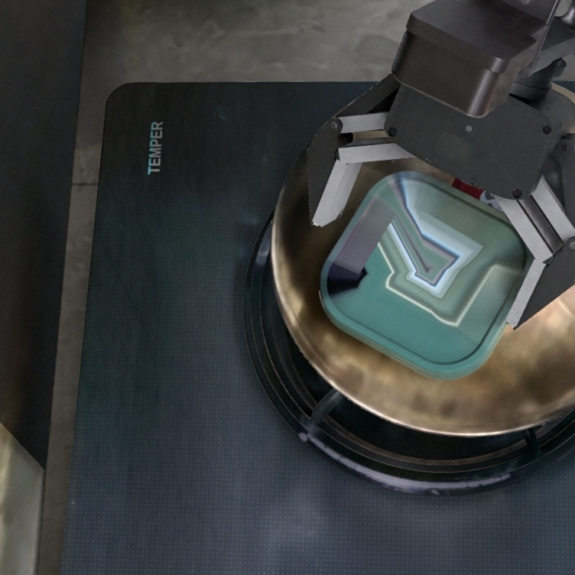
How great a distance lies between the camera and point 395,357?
0.792m

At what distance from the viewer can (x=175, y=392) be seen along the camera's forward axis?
2.730ft

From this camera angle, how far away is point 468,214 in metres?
0.804

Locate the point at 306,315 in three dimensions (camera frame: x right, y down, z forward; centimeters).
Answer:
(1.0, 1.5, 80.6)

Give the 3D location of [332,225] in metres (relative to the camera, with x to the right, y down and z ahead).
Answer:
(0.024, -0.034, 0.831)

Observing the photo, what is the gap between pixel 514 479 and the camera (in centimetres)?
79.3

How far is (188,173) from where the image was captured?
34.68 inches

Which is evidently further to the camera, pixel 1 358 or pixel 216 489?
pixel 1 358

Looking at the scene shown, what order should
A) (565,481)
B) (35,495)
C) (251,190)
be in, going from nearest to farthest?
(565,481) → (251,190) → (35,495)

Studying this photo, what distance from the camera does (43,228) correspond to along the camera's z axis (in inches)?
38.95

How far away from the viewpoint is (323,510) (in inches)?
31.53

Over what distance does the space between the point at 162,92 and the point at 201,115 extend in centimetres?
2.9

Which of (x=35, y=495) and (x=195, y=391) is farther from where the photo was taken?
(x=35, y=495)

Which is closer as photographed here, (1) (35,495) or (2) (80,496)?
(2) (80,496)

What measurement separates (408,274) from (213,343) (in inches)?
4.68

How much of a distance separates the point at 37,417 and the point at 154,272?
168 millimetres

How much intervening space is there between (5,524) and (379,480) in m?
0.241

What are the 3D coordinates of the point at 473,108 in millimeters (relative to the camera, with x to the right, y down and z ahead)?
(76, -73, 621)

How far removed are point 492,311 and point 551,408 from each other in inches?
2.33

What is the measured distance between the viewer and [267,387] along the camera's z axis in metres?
0.822

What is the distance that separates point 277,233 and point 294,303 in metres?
0.040

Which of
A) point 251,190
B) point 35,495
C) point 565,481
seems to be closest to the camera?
point 565,481

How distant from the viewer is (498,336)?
0.788 metres
